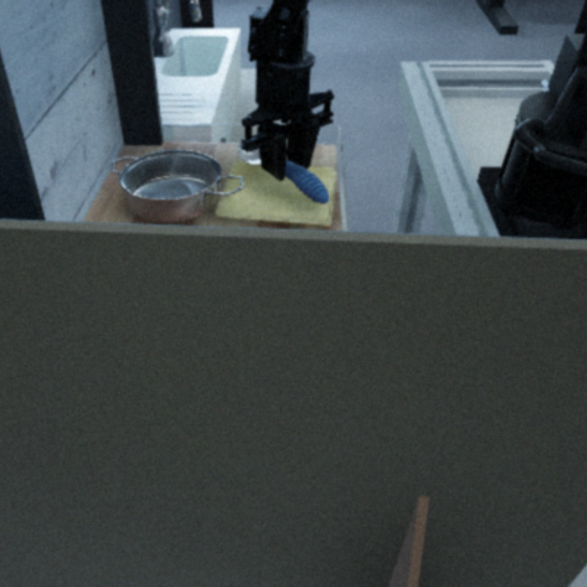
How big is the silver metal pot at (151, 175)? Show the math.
Actual size ≈ 9.7 cm
Edges: (126, 193), (226, 176)
Apparent size = √((226 − 126)² + (193 − 176)²) = 101 px
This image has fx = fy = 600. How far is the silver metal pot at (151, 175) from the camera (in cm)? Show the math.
Depth = focal length × actual size / apparent size = 600 × 9.7 / 101 = 57.6 cm
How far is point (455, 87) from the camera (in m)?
0.870
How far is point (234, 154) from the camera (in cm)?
66.4
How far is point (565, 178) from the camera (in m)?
0.493
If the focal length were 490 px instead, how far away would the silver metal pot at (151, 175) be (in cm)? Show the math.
Depth = focal length × actual size / apparent size = 490 × 9.7 / 101 = 47.1 cm
